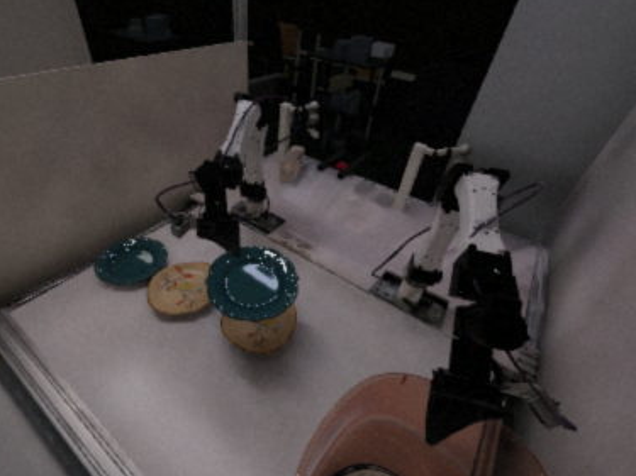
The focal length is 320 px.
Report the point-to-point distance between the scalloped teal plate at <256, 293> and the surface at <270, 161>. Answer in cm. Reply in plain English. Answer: Straight-line distance, the scalloped teal plate at <256, 293> to the surface at <270, 161>: 101.9 cm.
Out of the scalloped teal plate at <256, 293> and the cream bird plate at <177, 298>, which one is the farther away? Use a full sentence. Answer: Checking the scalloped teal plate at <256, 293> against the cream bird plate at <177, 298>, the farther from the camera turns out to be the cream bird plate.
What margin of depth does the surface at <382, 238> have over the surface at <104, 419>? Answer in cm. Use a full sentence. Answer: The surface at <382, 238> is more remote from the camera than the surface at <104, 419> by 59.6 cm.
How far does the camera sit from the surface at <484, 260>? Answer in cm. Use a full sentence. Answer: The range from the camera to the surface at <484, 260> is 54.9 cm.
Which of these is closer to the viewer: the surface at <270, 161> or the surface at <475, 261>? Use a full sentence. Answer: Between the surface at <270, 161> and the surface at <475, 261>, the lens is nearest to the surface at <475, 261>.
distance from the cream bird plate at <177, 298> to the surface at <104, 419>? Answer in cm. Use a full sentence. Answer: The vector from the cream bird plate at <177, 298> to the surface at <104, 419> has a length of 32.7 cm.
